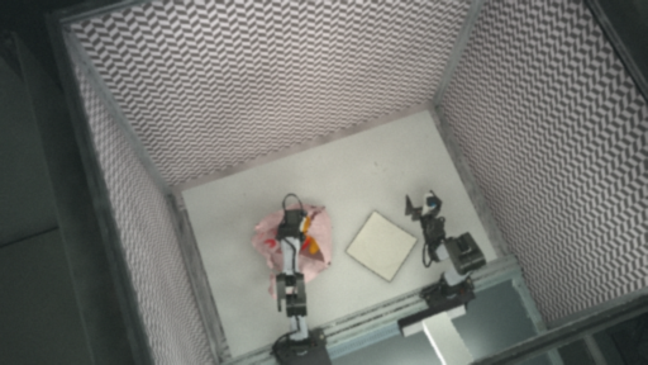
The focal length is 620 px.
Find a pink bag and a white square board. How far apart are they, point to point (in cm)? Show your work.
Pink bag: at (322, 259), depth ≈ 245.3 cm
White square board: at (380, 236), depth ≈ 248.5 cm
Offset in the image plane ≈ 24.8 cm
Depth offset = 248.5 − 245.3 = 3.2 cm
Total distance = √(offset in the image plane² + depth offset²) = √(24.8² + 3.2²) = 25.0 cm
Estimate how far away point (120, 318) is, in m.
1.53
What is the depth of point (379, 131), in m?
2.65
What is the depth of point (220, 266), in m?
2.44
